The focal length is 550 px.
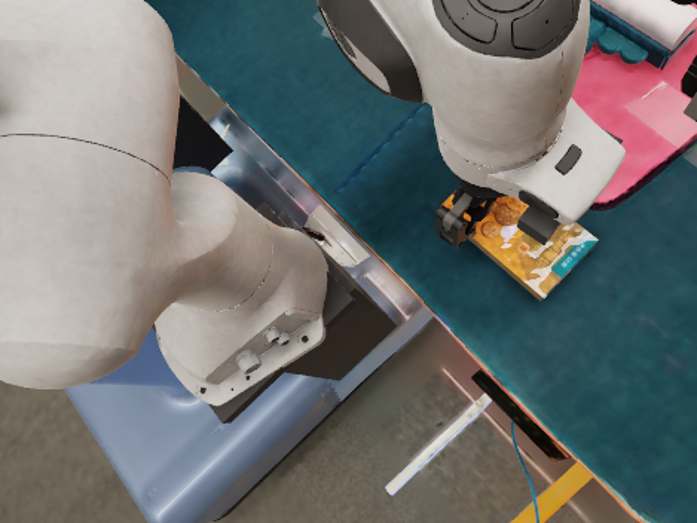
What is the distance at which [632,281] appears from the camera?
0.58m

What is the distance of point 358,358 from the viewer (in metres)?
0.95

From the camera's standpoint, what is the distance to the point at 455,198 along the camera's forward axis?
1.679 feet

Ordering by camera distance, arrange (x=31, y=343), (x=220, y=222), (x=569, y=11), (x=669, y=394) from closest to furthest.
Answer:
(x=569, y=11) → (x=31, y=343) → (x=220, y=222) → (x=669, y=394)

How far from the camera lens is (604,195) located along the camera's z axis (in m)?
0.61

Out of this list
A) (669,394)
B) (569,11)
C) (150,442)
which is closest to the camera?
(569,11)

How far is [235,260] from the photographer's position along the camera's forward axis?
44.9cm

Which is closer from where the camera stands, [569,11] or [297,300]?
[569,11]

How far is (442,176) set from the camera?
65.9cm

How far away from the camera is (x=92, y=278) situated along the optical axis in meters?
0.29

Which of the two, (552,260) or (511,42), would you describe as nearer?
(511,42)

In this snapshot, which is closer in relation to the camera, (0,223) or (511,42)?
(511,42)

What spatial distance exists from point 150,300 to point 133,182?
70 millimetres

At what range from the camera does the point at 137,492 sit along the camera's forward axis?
1026 millimetres

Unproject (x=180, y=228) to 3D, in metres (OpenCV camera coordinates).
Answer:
(-0.112, -0.022, 0.372)

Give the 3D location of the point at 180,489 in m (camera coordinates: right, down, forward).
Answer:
(-0.299, 0.406, 0.997)

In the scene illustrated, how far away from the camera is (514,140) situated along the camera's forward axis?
32.3 cm

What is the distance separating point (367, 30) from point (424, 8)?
0.06m

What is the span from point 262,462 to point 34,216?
0.88 m

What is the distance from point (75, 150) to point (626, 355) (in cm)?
53.2

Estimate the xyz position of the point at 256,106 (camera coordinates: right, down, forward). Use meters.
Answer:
(-0.124, -0.210, 0.745)

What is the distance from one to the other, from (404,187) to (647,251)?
27.5 centimetres

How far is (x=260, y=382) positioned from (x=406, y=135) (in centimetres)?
34.3
